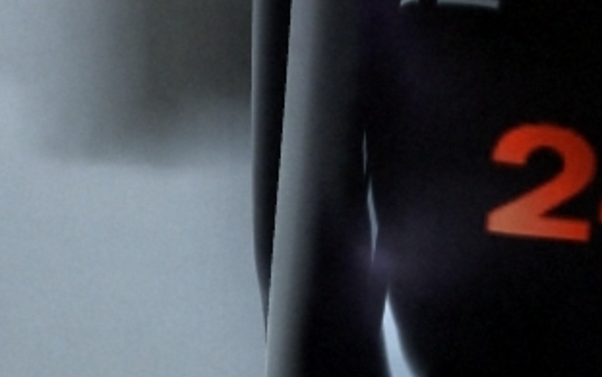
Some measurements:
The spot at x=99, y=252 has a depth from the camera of 16.1 centimeters.
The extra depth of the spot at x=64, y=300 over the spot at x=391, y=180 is 6.7 centimeters.
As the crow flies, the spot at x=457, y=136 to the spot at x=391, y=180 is 0.5 centimeters.
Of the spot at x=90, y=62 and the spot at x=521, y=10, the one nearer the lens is the spot at x=521, y=10.
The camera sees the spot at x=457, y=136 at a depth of 9.6 centimeters.
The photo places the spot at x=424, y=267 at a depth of 9.9 centimeters.
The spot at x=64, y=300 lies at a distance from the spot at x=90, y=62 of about 3.0 centimeters.
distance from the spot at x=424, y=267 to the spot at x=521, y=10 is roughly 1.8 centimeters
